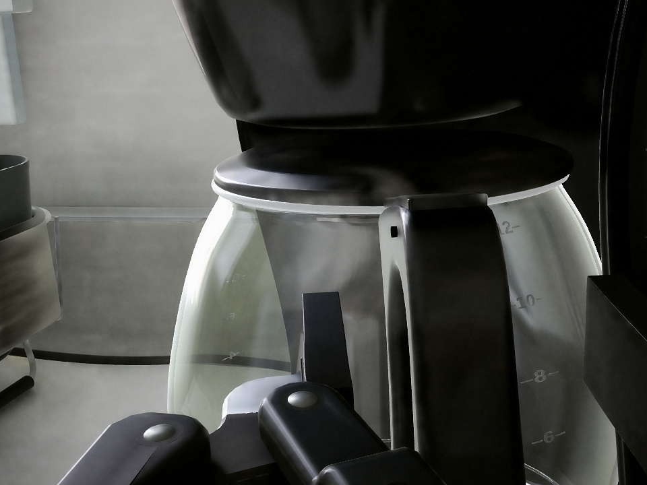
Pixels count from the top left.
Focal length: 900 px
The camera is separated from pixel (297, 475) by 0.106 m.
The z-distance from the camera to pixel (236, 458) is 0.117 m.
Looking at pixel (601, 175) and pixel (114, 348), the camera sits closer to pixel (601, 175).
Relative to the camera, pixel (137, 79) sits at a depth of 0.620 m.
